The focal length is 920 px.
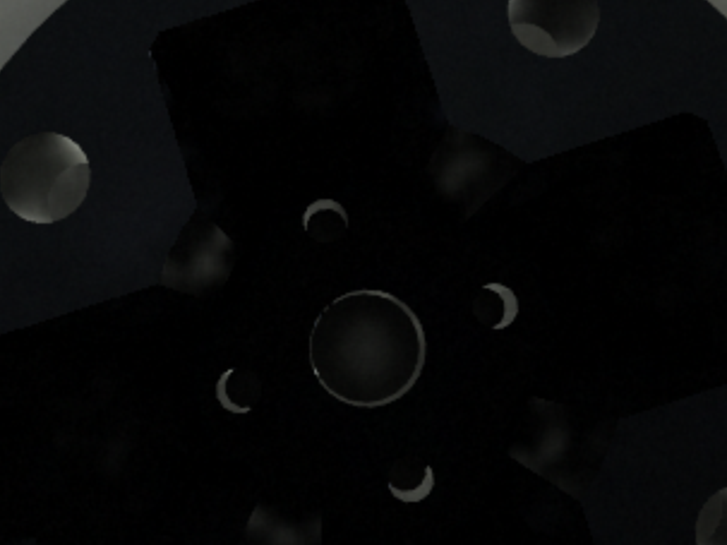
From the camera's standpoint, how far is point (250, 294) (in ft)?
0.294

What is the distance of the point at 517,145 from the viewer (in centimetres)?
6.0

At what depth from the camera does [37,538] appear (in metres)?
0.057

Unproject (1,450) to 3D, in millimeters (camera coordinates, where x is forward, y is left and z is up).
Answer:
(63, 25, -12)

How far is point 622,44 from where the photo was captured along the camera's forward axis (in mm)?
61

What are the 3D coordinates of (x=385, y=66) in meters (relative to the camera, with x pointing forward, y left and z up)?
(0.075, -0.002, 0.017)

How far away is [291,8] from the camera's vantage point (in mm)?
63

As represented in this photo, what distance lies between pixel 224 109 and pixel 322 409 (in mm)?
31

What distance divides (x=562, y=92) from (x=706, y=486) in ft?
0.087

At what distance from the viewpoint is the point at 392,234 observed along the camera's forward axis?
3.56 inches

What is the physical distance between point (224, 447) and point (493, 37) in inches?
1.89

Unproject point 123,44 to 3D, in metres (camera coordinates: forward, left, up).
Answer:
(0.060, 0.016, 0.015)

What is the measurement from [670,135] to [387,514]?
0.044m

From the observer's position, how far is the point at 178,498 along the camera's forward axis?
82 millimetres

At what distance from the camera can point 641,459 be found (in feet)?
0.193

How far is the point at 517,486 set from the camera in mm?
83

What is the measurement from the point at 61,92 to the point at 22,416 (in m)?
0.022
